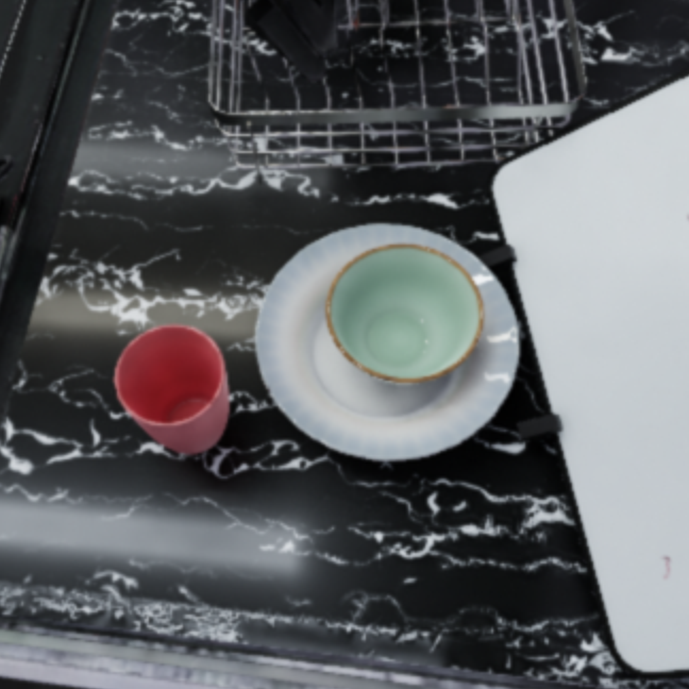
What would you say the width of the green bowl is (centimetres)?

12.2 centimeters

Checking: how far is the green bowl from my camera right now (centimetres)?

63.5 centimeters

